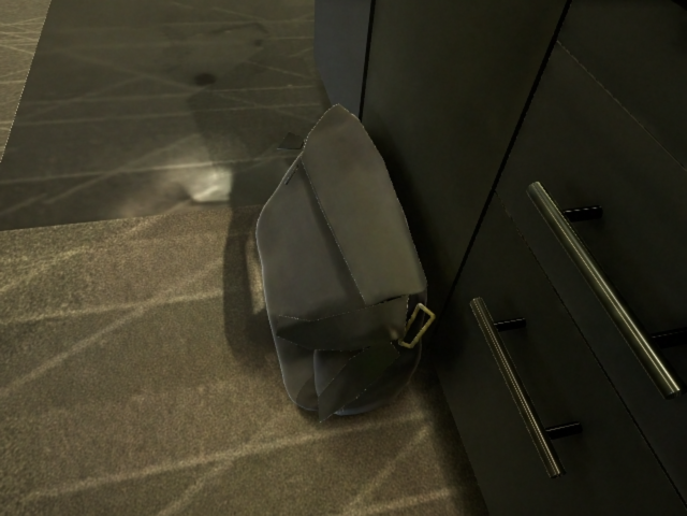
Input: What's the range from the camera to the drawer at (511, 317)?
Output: 45.2 cm
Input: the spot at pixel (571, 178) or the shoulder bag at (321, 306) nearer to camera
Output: the spot at pixel (571, 178)
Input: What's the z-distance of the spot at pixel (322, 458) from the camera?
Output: 67.3 cm
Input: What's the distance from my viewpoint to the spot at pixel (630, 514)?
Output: 33.2 cm
